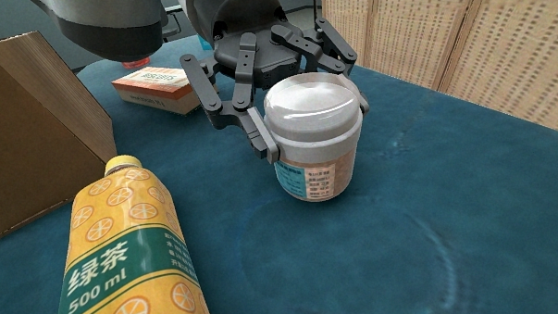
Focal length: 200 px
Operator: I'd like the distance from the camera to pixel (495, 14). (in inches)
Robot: 21.5
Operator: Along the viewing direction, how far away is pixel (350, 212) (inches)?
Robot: 6.5
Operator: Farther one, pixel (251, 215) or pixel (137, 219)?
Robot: pixel (251, 215)
